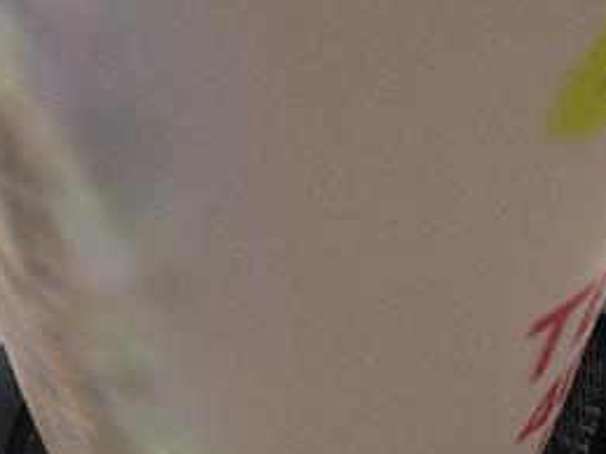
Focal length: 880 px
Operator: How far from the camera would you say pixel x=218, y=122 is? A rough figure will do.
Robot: 2 inches
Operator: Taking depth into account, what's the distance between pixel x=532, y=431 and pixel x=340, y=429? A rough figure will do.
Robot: 1 inch
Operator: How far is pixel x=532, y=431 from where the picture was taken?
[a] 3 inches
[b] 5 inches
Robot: [a]
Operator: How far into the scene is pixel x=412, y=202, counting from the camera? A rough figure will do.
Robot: 2 inches
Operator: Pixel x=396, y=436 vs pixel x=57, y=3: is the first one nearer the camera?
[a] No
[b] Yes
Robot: [a]
